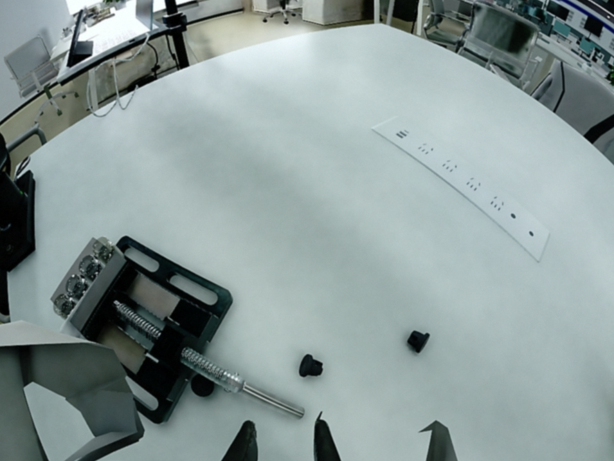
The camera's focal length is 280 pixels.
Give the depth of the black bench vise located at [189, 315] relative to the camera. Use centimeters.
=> 20.8 centimeters
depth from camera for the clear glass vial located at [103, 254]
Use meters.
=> 0.201 meters
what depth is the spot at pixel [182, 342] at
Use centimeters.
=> 17.4 centimeters
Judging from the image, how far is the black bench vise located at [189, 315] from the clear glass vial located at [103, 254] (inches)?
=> 3.8 inches
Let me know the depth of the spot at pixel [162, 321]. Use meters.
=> 0.225 meters
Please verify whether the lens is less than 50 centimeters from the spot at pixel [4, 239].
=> yes
